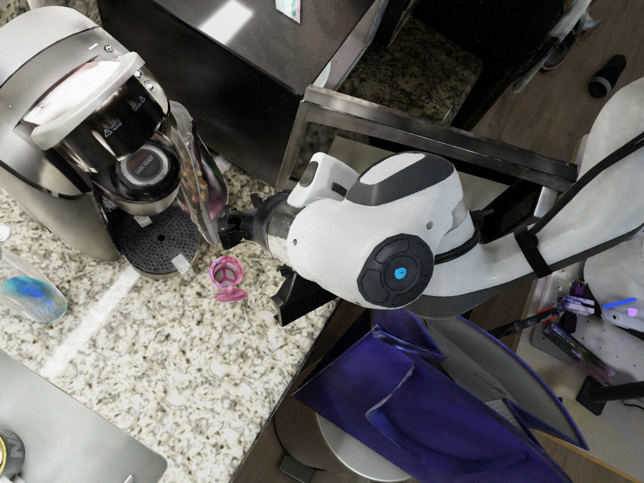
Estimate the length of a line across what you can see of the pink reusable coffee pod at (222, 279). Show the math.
Actual span ≈ 4.5 cm
Edge pixels: (212, 281), (242, 276)
Span in pixels = √((242 - 212)² + (281 - 276)²) = 30 px
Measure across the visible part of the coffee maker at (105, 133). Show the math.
Actual span ≈ 22.3 cm
Edge pixels: (22, 202), (162, 88)
Span in pixels = √((162 - 22)² + (202 - 88)²) = 181 px
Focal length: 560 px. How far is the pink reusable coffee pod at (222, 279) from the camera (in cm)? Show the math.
Depth = focal length · actual span / span in pixels = 560 · 4.5 / 30 = 84.0 cm
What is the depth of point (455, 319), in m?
0.79
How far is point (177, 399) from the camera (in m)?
0.81
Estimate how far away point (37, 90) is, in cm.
59.7
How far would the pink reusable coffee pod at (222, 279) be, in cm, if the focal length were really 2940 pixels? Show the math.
Depth = focal length · actual span / span in pixels = 2940 · 4.5 / 30 = 441.0 cm
